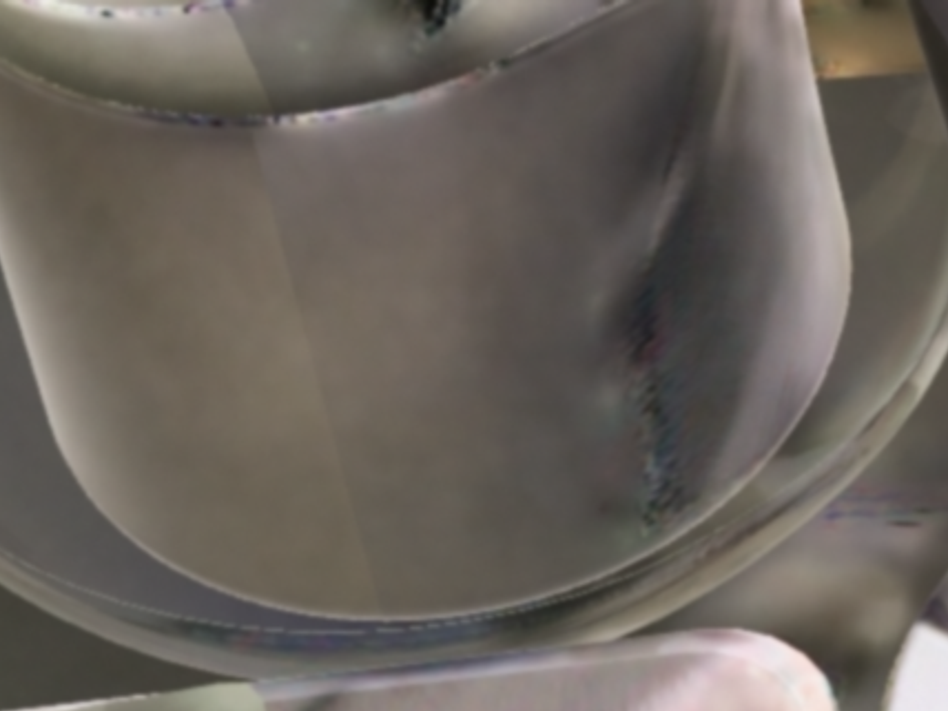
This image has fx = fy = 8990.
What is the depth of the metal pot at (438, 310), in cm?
161.6
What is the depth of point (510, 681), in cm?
155.0
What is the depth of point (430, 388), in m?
1.557
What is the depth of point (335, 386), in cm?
155.6
